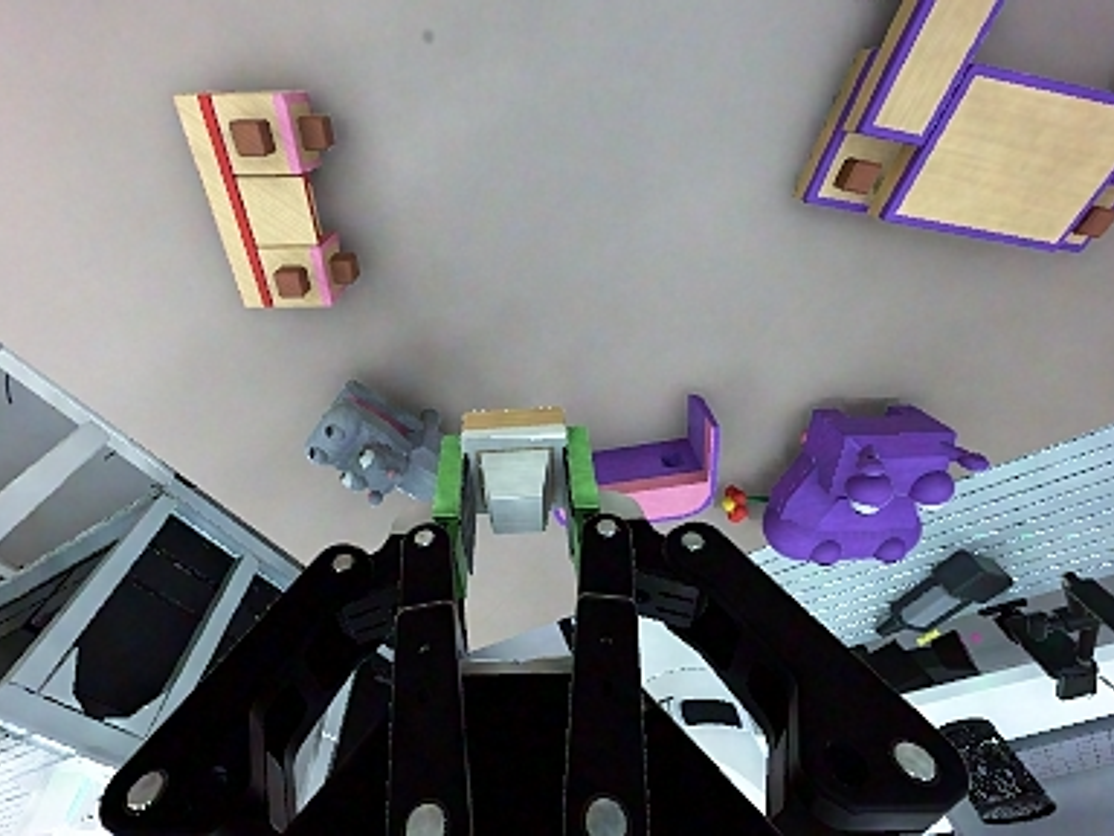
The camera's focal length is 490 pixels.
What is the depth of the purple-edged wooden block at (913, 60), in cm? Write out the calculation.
Real span ≈ 3.6 cm
Endpoints: (881, 44), (959, 83)
Span in pixels = sqrt((959 - 881)^2 + (83 - 44)^2) = 87 px
Depth = focal length * real span / span in pixels = 490 * 3.6 / 87 = 20.3 cm
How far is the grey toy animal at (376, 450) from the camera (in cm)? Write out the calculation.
Real span ≈ 5.8 cm
Endpoints: (362, 490), (394, 403)
Span in pixels = sqrt((394 - 362)^2 + (490 - 403)^2) = 93 px
Depth = focal length * real span / span in pixels = 490 * 5.8 / 93 = 30.6 cm
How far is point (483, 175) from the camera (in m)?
0.255
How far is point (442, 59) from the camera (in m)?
0.227
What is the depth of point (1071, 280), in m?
0.288
